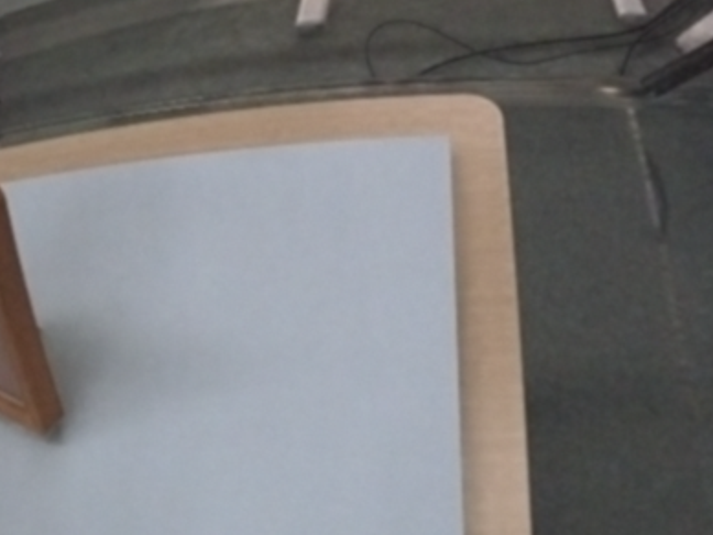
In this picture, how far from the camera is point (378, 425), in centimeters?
38.9 cm

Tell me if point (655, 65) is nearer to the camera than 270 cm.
Yes

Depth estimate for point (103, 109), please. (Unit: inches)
57.6 in

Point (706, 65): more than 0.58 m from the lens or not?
Yes

